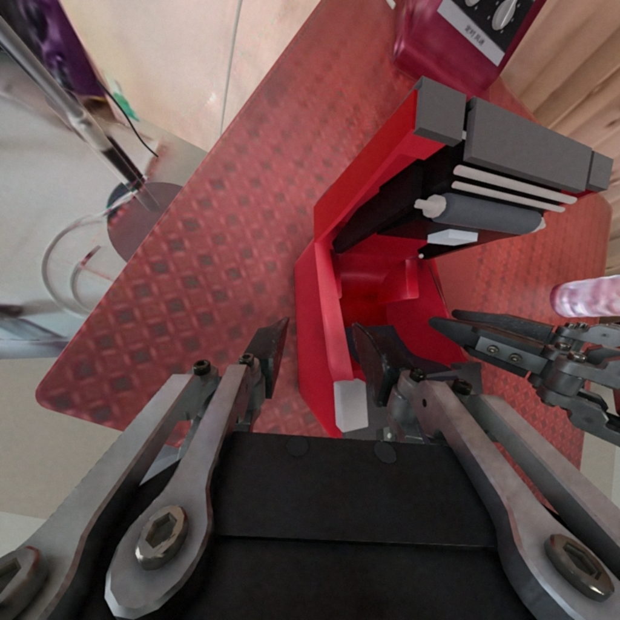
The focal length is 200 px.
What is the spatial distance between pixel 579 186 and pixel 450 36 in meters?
0.368

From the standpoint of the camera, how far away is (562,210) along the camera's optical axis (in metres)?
0.089

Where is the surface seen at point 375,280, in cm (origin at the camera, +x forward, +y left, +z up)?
(20.4, -6.9, 3.1)

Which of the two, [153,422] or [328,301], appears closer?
[153,422]

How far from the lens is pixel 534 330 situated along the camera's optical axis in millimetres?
141

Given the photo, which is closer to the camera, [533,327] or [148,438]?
[148,438]

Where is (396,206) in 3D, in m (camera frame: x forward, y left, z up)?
(0.083, -0.037, 0.044)

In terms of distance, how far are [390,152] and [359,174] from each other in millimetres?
20

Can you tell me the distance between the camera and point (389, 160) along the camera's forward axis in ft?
0.229

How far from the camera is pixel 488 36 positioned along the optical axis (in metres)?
0.263

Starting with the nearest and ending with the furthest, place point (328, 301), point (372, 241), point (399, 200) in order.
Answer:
1. point (399, 200)
2. point (328, 301)
3. point (372, 241)

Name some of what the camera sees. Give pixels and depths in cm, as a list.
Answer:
- plastic water bottle (601,294): 29.2 cm

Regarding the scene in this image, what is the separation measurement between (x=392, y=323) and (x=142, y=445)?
0.217m

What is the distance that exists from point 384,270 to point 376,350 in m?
0.130

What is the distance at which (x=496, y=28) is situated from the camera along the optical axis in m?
0.256

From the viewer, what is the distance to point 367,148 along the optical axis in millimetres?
79

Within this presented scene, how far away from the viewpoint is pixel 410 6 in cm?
27.1

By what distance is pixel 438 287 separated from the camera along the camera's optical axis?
0.170 m
